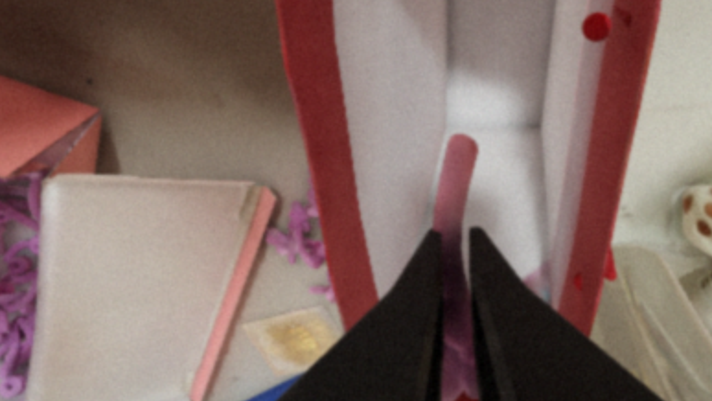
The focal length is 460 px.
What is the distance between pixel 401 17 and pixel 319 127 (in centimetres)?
10.4

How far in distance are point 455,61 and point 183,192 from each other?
22.7cm

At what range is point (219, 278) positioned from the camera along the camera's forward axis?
471 mm

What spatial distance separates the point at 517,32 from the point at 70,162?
1.065 feet

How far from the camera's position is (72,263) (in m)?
0.398

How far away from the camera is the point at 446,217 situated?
105mm

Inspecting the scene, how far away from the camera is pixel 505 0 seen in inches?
10.90

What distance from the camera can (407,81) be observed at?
8.55 inches

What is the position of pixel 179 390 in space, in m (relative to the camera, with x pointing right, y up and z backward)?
(-0.170, -0.194, -0.574)

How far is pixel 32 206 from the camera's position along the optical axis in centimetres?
42.9

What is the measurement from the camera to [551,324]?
64 millimetres

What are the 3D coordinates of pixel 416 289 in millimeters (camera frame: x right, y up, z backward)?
(12, -15, -80)

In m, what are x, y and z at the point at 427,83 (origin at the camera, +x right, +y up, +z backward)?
(0.045, 0.069, -0.256)

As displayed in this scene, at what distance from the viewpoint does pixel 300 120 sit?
0.366 ft

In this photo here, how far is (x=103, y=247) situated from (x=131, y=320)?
0.100m

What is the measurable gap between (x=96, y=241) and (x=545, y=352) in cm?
38.9

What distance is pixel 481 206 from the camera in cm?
25.8
